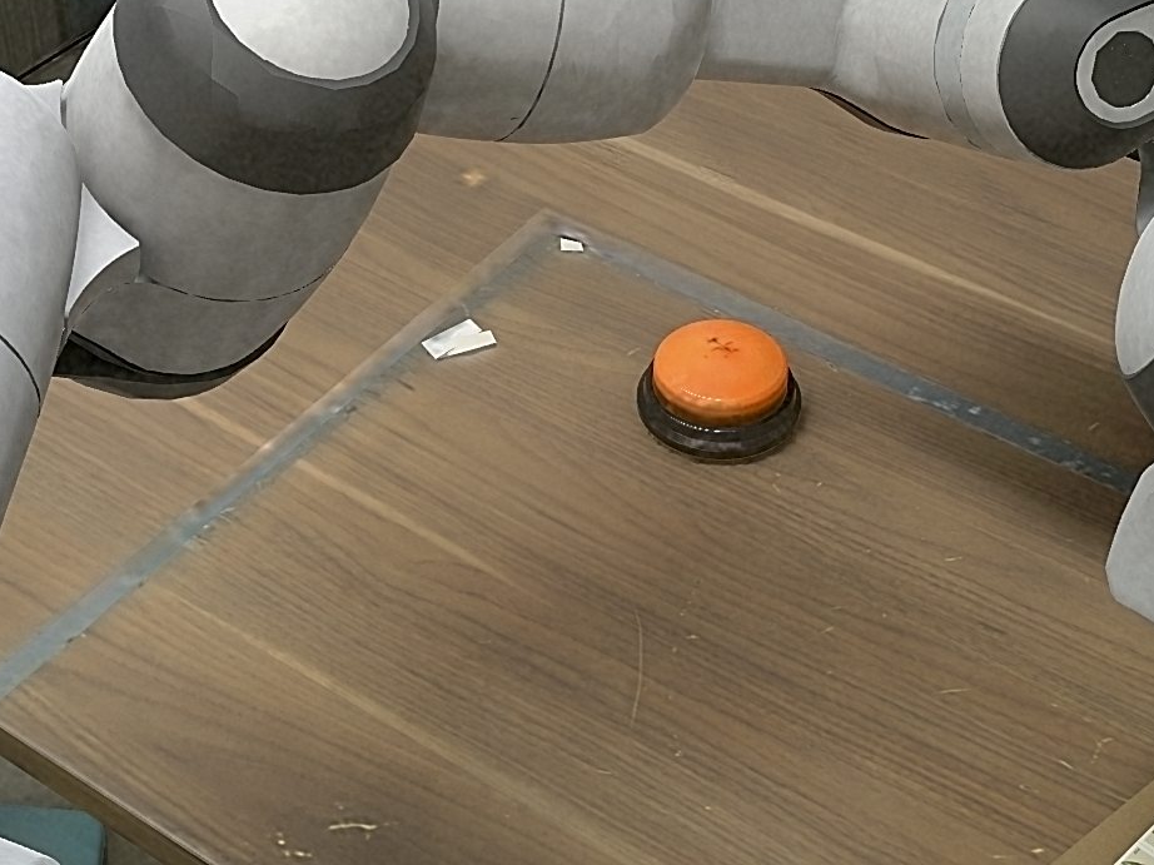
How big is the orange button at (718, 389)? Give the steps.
True span ≈ 8.8 cm
Edge pixels: (639, 380), (802, 400)
Apparent span = √((802 − 639)² + (400 − 380)²) = 164 px
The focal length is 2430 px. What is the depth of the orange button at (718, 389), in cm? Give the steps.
Depth = focal length × true span ÷ apparent span = 2430 × 8.8 ÷ 164 = 130.4 cm
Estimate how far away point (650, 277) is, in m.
1.413
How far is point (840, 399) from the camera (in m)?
1.328
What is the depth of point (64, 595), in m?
1.210
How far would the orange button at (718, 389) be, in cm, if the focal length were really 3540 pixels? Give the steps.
Depth = focal length × true span ÷ apparent span = 3540 × 8.8 ÷ 164 = 190.0 cm
